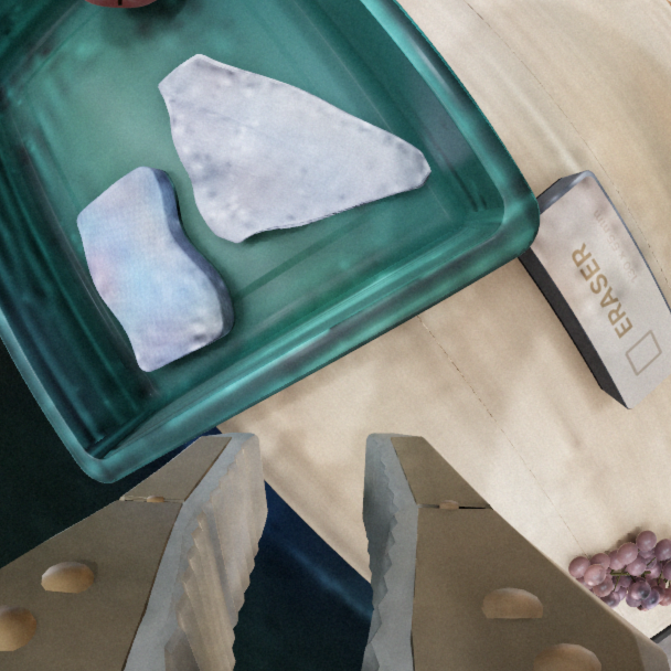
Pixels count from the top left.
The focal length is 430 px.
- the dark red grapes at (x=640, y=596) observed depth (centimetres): 22.7
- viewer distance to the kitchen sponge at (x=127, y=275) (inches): 9.1
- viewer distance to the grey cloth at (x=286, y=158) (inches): 8.3
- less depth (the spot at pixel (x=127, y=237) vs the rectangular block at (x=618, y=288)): rectangular block at (x=618, y=288)
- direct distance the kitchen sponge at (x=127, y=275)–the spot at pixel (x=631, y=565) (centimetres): 41.0
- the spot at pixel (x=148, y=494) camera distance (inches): 2.7
